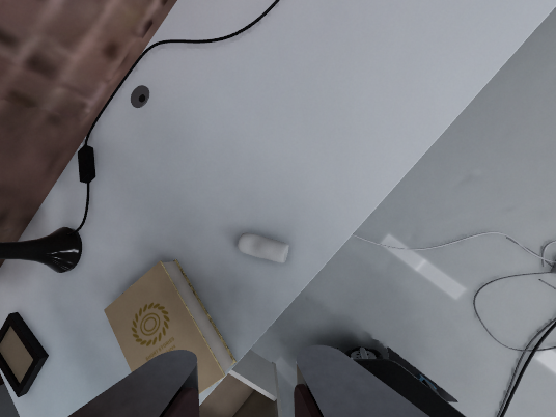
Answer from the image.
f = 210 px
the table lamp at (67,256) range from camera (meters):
0.431
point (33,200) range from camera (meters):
0.487
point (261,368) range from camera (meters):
0.590
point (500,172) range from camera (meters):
0.948
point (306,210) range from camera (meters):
0.356
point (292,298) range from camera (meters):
0.336
